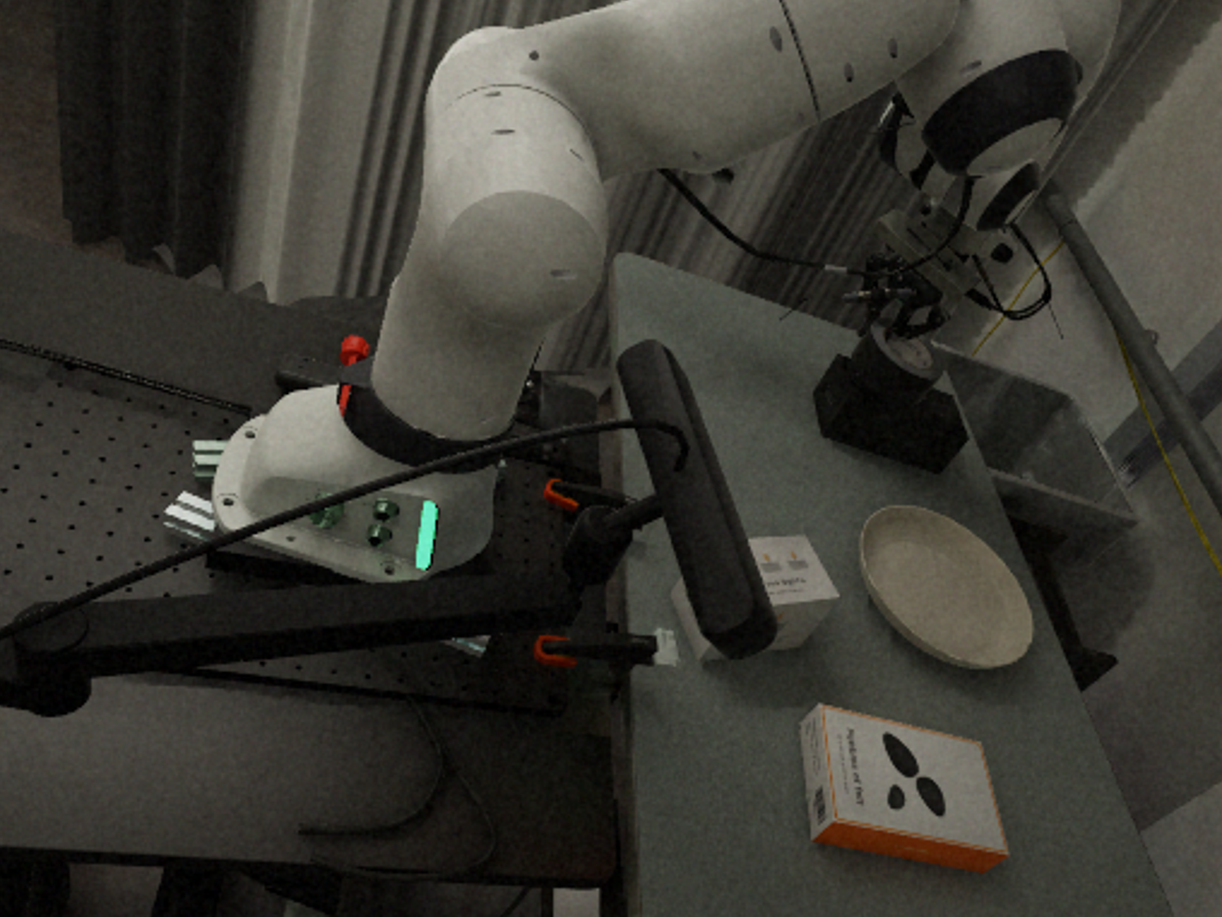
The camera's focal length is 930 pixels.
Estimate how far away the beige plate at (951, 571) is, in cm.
112.9
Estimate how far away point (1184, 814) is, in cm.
136.0
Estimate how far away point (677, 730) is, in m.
0.868
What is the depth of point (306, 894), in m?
1.313
